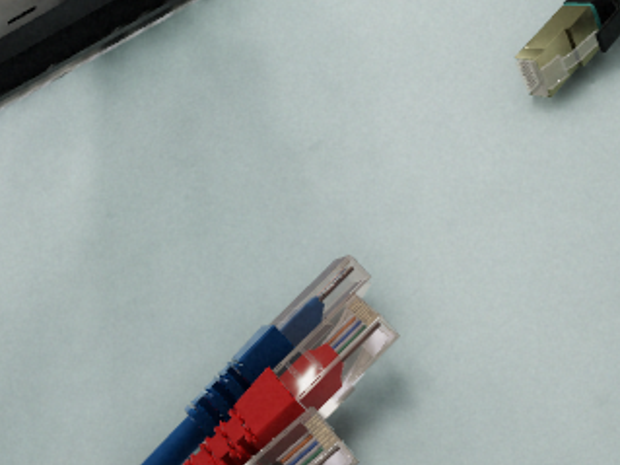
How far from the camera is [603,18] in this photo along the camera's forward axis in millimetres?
231

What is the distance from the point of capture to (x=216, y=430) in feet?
0.576

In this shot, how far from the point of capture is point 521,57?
0.225 meters

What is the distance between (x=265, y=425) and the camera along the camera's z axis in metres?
0.168

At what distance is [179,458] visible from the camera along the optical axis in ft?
0.603

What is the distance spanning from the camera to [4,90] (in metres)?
0.425

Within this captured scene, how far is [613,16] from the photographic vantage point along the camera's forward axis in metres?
0.226

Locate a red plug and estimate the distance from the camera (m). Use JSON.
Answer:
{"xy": [341, 351], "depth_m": 0.171}

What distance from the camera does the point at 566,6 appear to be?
23.2cm
